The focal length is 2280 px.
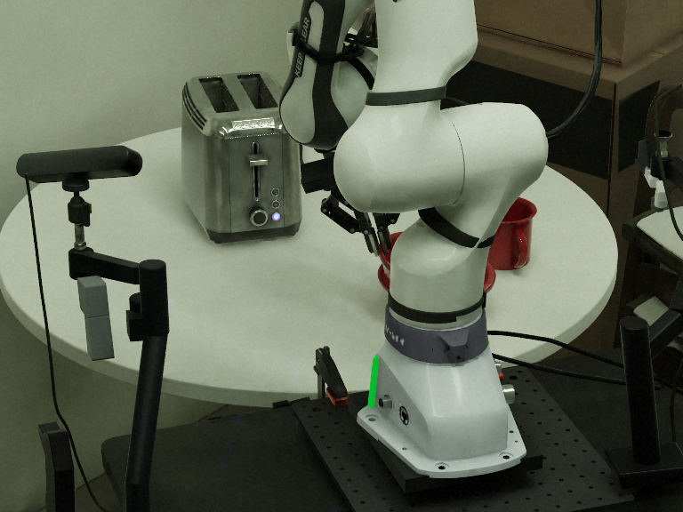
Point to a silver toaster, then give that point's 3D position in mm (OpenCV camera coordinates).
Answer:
(231,127), at (-159, -186, 3296)

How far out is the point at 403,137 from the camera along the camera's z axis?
8.255 ft

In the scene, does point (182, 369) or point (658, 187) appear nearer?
point (658, 187)

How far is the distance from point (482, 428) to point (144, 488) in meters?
0.396

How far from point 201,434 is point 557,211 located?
858mm

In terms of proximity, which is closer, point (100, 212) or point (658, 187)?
point (658, 187)

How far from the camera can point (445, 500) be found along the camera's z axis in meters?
2.641

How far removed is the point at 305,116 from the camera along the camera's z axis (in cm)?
287.5

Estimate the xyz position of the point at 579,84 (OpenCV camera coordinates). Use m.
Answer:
(0.411, -0.298, 3.944)

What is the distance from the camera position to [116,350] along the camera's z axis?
3.077 metres

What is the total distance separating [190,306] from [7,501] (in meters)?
0.829

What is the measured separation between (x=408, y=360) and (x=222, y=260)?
2.398ft

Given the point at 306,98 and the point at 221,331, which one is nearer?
the point at 306,98

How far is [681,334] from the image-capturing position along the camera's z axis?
3665 mm

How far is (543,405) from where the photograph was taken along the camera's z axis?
2.842m

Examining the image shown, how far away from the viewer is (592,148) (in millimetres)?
3974

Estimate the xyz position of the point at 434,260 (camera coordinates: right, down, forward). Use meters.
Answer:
(0.106, 0.005, 2.596)

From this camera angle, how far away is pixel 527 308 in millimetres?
3191
